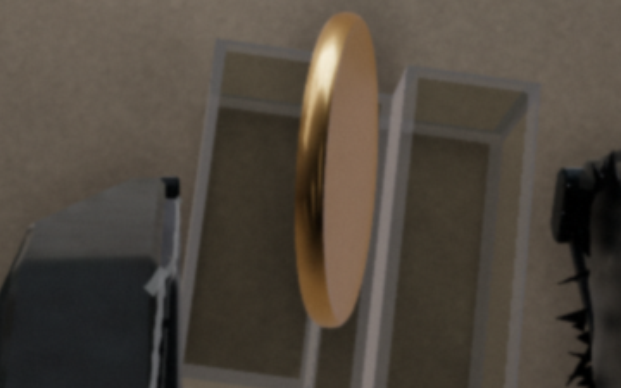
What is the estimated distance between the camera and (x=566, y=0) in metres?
0.145

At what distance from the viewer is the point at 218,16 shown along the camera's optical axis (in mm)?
141

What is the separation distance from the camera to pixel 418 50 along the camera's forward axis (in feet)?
0.467

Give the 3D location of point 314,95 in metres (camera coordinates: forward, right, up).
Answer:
(0.107, 0.000, 0.007)

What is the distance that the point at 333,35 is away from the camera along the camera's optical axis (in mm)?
110

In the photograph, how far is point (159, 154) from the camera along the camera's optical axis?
0.137 meters

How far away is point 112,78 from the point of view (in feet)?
0.455

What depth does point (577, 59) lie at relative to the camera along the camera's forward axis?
0.472 ft

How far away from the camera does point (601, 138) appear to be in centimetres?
14.2

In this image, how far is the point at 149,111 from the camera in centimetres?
13.8

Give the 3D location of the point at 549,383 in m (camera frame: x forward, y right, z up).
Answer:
(0.135, 0.022, -0.017)
